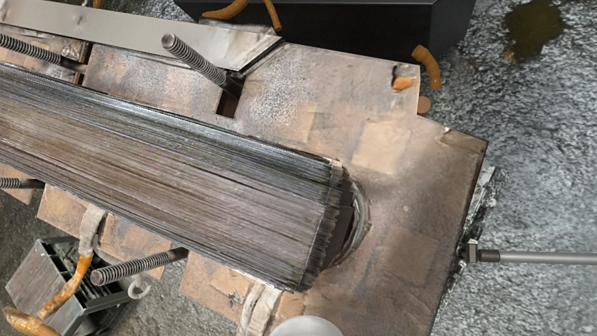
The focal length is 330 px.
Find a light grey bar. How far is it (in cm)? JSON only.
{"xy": [205, 39], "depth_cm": 29.1}
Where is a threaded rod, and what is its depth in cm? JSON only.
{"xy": [188, 55], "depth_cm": 22.3}
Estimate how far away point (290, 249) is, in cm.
17.3
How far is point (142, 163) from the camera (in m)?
0.210
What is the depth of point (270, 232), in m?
0.177
